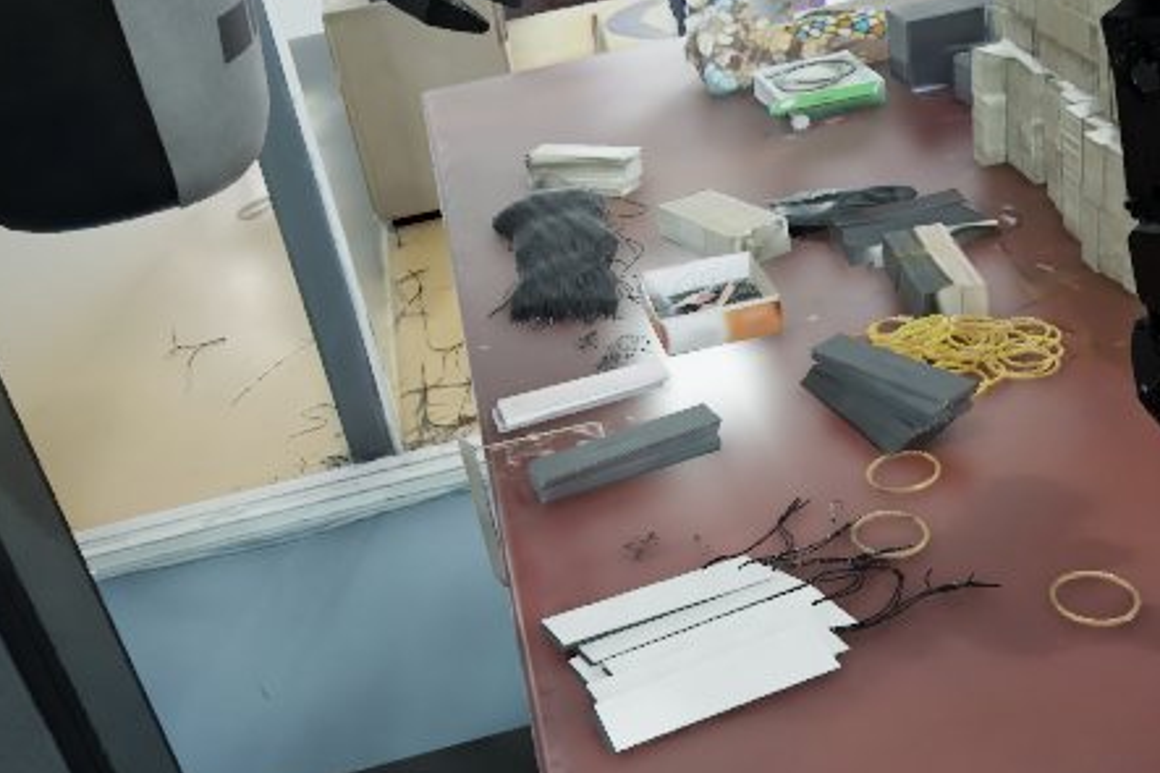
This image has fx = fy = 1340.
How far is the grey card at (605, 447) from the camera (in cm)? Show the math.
Actual size ≈ 12.8 cm
Edges: (537, 471), (713, 411)
Size in pixels = √((713 - 537)² + (471 - 411)²) = 186 px
Depth = focal length · actual size / size in pixels = 1340 · 12.8 / 186 = 92.2 cm
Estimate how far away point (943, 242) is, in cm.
108.5
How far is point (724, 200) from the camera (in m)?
1.247
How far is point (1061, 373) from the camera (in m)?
0.939
